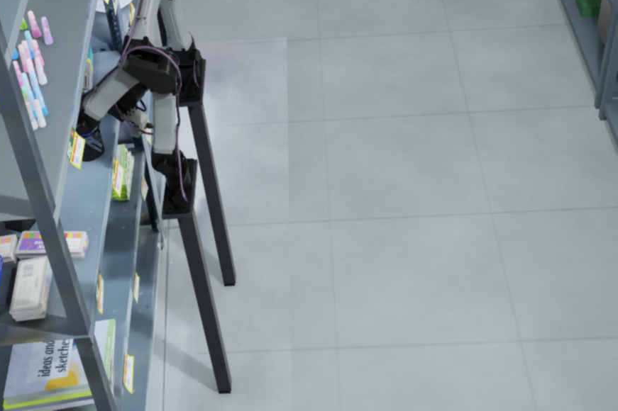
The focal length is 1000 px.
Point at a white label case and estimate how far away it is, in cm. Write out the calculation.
Position in the image: (37, 276)
Edges: (14, 283), (46, 289)
Size in pixels = sqrt((46 - 14)^2 + (289 - 283)^2) = 33 px
Physical size ≈ 8.0 cm
Distance from the camera = focal length * physical size / size in pixels = 1000 * 8.0 / 33 = 242.4 cm
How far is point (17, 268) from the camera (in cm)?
242.9
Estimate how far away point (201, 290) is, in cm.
286.1
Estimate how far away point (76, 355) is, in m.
2.650
